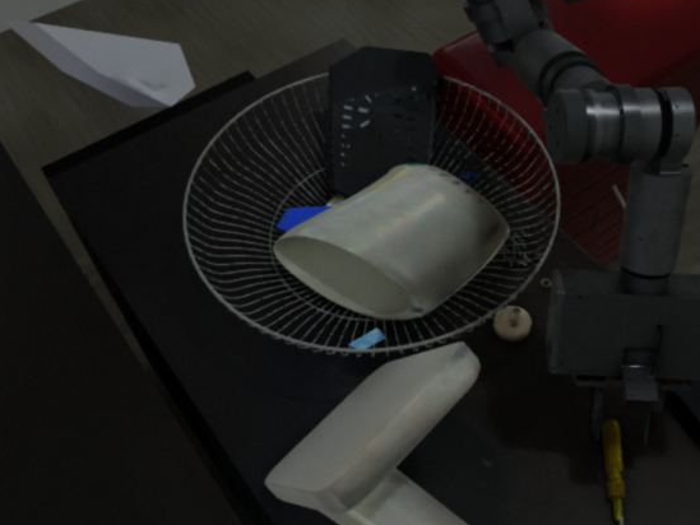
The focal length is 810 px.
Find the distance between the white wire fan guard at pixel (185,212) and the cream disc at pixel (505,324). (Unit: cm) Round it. 37
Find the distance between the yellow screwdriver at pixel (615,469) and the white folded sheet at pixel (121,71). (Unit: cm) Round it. 95
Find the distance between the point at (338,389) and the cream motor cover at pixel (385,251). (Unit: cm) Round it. 15
